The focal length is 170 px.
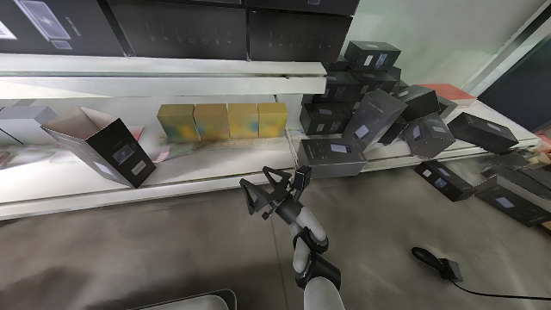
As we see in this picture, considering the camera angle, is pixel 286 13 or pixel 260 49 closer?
pixel 286 13

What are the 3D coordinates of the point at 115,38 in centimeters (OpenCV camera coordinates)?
(-23.6, -17.3, 24.8)

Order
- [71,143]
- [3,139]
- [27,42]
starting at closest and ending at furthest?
[27,42]
[71,143]
[3,139]

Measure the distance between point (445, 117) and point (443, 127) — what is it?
0.33m

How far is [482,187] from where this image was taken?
713 millimetres

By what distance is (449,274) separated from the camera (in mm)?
480

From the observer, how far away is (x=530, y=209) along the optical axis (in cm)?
63.1

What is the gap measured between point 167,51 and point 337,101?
58.3cm

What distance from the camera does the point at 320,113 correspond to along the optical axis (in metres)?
0.61

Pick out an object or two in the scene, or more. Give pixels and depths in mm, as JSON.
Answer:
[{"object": "power bank box", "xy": [322, 154], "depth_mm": 485}, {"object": "black cardboard", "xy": [545, 176], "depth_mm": 758}, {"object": "yellow carton", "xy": [174, 122], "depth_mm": 492}]

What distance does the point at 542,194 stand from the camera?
0.70 metres

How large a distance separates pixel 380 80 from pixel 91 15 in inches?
31.80

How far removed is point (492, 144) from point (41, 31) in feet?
4.21

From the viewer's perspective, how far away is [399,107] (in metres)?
0.48

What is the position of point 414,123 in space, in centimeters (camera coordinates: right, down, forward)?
(53.6, -12.1, 64.7)

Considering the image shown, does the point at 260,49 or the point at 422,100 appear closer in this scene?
the point at 260,49

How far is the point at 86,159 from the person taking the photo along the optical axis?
0.37 meters

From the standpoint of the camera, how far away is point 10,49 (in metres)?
0.24
